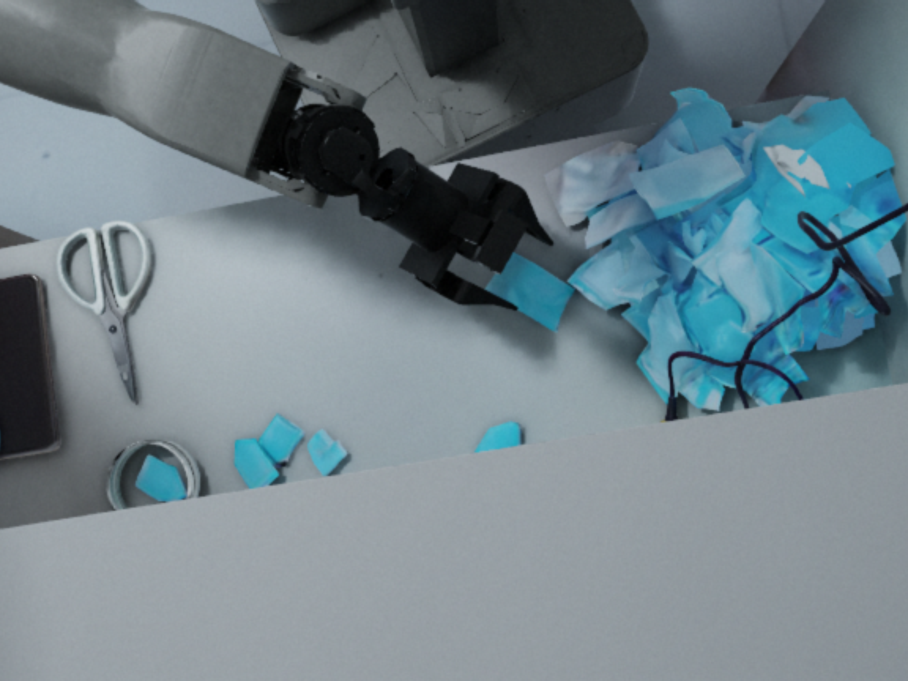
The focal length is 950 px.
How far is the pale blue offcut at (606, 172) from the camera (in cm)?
84.3
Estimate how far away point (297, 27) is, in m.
1.417
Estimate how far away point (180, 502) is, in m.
0.541
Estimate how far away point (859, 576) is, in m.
0.498
